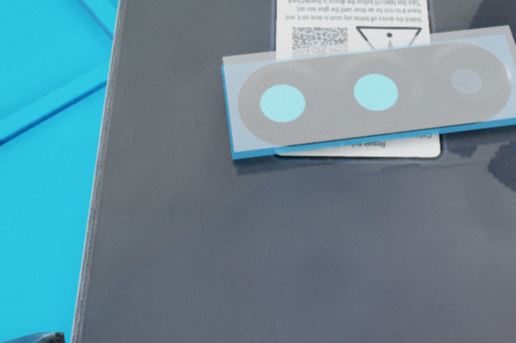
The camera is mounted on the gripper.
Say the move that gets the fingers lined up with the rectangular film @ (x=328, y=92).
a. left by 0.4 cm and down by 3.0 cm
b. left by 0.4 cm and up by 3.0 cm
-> b.
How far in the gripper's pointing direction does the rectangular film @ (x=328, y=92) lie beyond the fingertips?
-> 1.9 cm
